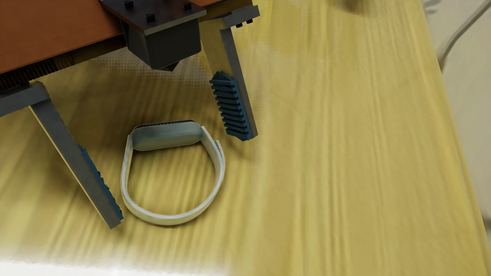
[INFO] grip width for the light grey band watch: 63 mm
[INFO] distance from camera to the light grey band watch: 208 mm
